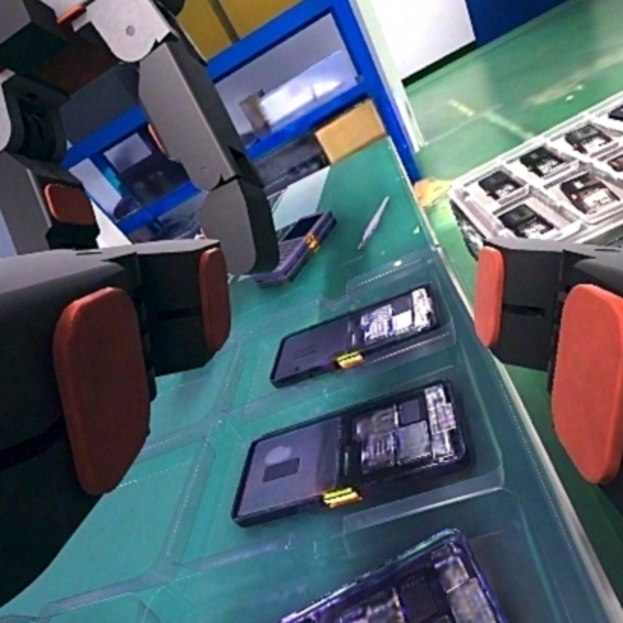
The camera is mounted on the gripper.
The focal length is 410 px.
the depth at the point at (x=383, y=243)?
39.8 centimeters
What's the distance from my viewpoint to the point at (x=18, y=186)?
30.2 centimeters
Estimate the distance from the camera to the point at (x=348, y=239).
45.2 centimeters
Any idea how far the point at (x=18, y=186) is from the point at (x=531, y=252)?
32.4 centimeters
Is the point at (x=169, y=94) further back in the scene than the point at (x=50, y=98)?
no
